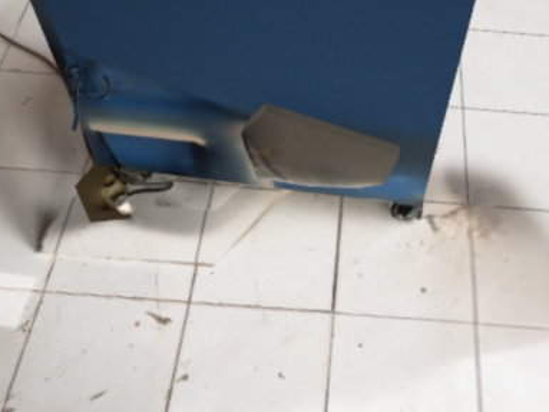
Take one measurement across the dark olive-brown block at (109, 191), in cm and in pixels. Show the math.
Physical span ~ 10.2 cm
Endpoints: (83, 203), (127, 184)
Span in pixels = sqrt((127 - 83)**2 + (203 - 184)**2) = 48 px
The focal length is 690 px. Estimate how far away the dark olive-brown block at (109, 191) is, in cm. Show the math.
Depth = focal length * physical span / span in pixels = 690 * 10.2 / 48 = 146.6 cm
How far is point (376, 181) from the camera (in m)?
1.384
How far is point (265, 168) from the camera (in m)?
1.384
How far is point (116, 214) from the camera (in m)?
1.516
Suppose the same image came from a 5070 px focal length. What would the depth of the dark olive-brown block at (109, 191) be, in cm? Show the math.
Depth = focal length * physical span / span in pixels = 5070 * 10.2 / 48 = 1077.4 cm
